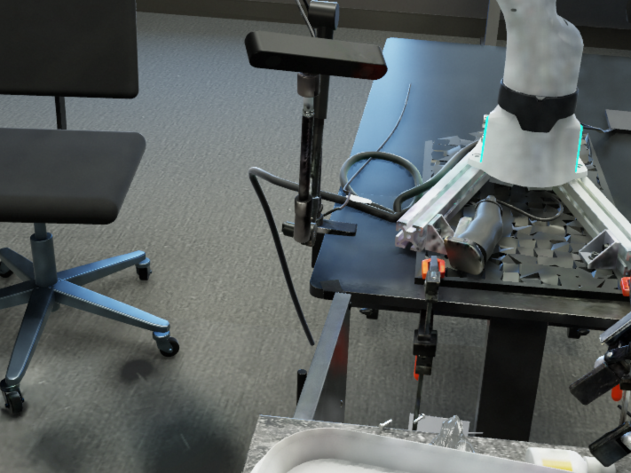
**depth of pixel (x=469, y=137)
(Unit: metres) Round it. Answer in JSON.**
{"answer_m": 1.7}

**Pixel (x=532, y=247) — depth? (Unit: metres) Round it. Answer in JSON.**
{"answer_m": 1.3}

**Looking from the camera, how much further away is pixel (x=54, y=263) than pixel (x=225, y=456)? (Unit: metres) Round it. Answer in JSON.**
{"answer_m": 0.3}

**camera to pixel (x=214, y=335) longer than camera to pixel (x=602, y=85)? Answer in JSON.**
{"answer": true}

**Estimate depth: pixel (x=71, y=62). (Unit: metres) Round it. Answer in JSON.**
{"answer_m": 2.3}

